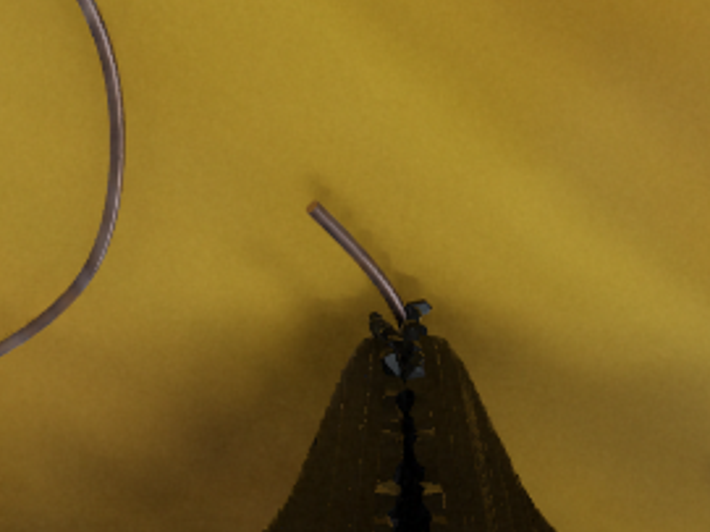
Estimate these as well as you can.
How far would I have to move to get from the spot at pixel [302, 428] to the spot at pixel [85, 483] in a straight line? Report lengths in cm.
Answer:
roughly 3.0 centimetres
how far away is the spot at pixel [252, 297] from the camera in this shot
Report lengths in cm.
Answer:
roughly 14.9 centimetres
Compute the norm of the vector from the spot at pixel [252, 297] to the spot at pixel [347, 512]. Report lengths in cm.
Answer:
roughly 4.8 centimetres
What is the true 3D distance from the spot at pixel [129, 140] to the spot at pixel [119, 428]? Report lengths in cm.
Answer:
roughly 4.3 centimetres
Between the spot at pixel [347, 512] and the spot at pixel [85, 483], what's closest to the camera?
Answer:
the spot at pixel [347, 512]
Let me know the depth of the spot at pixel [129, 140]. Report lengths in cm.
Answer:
roughly 13.5 centimetres
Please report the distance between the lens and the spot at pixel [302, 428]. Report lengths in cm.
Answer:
roughly 16.3 centimetres
